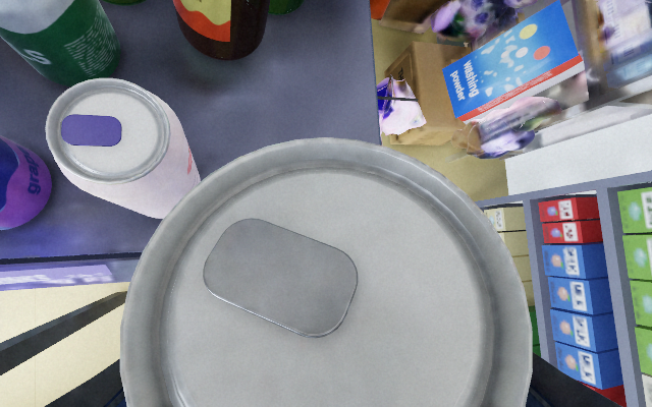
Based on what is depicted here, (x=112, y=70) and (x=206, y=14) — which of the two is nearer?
(x=206, y=14)

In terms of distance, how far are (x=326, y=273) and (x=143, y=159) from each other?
138 mm

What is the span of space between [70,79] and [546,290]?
5.312 ft

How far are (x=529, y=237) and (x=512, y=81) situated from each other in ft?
2.081

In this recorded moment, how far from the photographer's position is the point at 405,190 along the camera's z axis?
0.063 metres

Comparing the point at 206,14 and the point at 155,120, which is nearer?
the point at 155,120

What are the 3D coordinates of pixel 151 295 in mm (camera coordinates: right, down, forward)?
(-26, 14, 52)

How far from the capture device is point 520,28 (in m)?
1.325

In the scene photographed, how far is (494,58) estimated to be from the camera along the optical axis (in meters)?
1.412

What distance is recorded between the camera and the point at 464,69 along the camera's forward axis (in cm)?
149.4

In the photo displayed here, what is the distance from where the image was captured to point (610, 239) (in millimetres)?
1120

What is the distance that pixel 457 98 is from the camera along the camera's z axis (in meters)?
1.537

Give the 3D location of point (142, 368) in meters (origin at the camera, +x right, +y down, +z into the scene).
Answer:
(-0.024, 0.022, 0.046)

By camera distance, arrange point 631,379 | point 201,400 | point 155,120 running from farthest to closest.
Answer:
point 631,379 → point 155,120 → point 201,400

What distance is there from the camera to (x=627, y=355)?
108.3 centimetres

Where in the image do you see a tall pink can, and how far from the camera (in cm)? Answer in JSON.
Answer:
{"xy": [129, 136], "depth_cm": 15.7}

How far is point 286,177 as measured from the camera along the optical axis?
6.2cm

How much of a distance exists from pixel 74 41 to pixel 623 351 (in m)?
1.521

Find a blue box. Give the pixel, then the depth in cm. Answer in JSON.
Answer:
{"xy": [515, 66], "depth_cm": 134.5}
